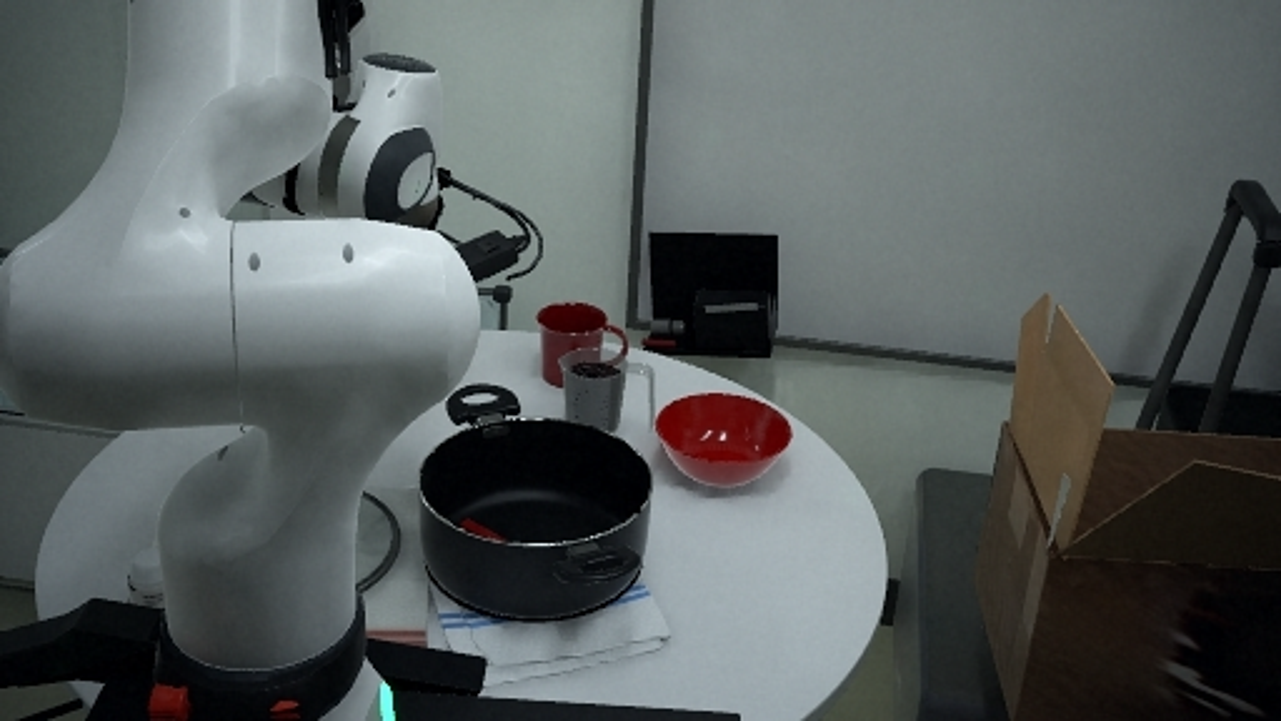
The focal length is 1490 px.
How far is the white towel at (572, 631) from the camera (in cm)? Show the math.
True size ≈ 21.9 cm
Opposite edges: (445, 634), (667, 629)
Size in pixels = sqrt((667 - 445)^2 + (634 - 629)^2) = 222 px
Depth = focal length * true size / size in pixels = 1490 * 21.9 / 222 = 147.0 cm
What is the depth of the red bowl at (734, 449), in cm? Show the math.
True size ≈ 15.6 cm
Opposite edges: (660, 440), (789, 440)
Size in pixels = 789 - 660 = 129 px
Depth = focal length * true size / size in pixels = 1490 * 15.6 / 129 = 180.2 cm
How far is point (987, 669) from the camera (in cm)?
205.0
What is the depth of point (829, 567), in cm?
160.6
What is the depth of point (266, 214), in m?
2.259
